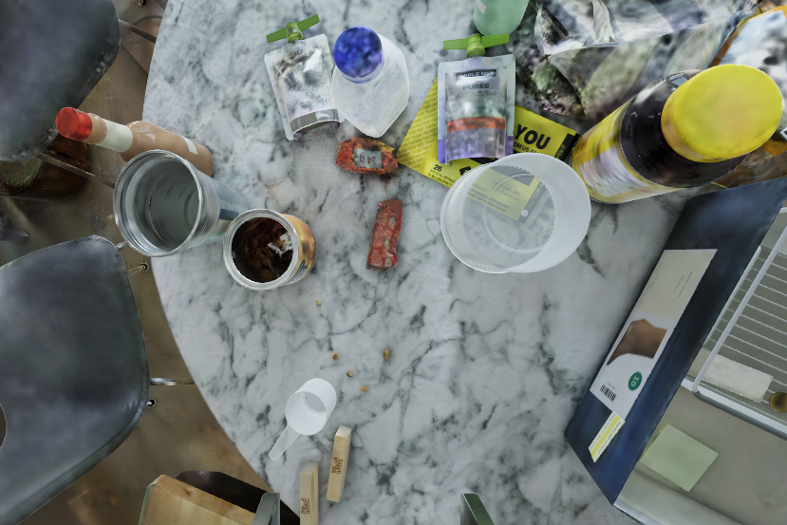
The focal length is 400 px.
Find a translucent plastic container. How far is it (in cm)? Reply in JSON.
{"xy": [542, 229], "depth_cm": 28.1}
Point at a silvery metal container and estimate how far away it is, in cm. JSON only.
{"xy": [202, 214], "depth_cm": 36.0}
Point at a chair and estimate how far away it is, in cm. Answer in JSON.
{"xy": [48, 372], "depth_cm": 93.2}
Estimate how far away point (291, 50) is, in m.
0.447
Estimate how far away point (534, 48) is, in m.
0.394
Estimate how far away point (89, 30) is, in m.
0.853
